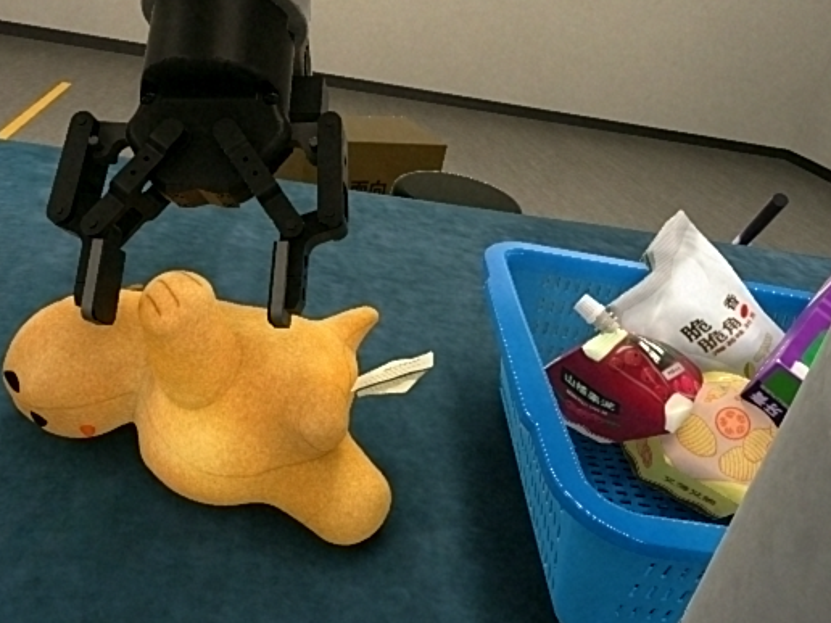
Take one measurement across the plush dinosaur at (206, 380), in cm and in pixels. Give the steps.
Real size ≈ 17.5 cm
Endpoints: (24, 324), (347, 424)
Size in the image = √((347 − 24)² + (424 − 324)²) = 338 px
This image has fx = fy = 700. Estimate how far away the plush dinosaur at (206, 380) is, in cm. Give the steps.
Distance = focal length × real size / size in the image = 700 × 17.5 / 338 = 36.2 cm
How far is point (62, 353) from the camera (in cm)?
34.7
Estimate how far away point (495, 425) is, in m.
0.476
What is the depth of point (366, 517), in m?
0.348
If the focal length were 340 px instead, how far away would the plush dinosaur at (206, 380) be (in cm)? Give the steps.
Distance = focal length × real size / size in the image = 340 × 17.5 / 338 = 17.6 cm
